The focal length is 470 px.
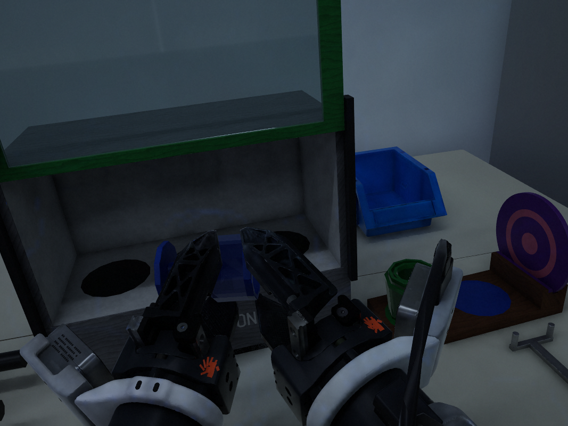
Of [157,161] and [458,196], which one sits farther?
[458,196]

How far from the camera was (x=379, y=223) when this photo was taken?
0.658 meters

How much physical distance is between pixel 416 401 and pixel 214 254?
0.170m

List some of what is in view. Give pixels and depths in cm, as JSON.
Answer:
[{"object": "roundel", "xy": [546, 244], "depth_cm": 48.4}, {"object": "blue bin", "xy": [380, 173], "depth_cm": 80.7}]

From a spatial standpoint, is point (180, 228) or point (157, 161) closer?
point (157, 161)

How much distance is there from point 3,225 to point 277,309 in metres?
0.233

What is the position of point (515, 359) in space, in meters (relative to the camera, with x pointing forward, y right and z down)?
(0.451, 0.223, 0.141)

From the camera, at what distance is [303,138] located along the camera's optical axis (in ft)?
1.754

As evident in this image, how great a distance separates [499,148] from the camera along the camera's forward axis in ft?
3.361

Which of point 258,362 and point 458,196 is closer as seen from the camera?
point 258,362

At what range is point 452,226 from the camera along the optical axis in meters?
0.697

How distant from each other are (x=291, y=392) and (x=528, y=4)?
950 mm

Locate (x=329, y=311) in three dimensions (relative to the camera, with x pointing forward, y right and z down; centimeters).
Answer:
(49.4, 4.8, 10.3)

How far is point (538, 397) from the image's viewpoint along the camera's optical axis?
0.409 metres

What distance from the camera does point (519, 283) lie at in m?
0.519

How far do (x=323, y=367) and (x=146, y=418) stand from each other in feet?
0.293

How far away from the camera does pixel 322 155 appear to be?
467 mm

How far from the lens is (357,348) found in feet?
0.772
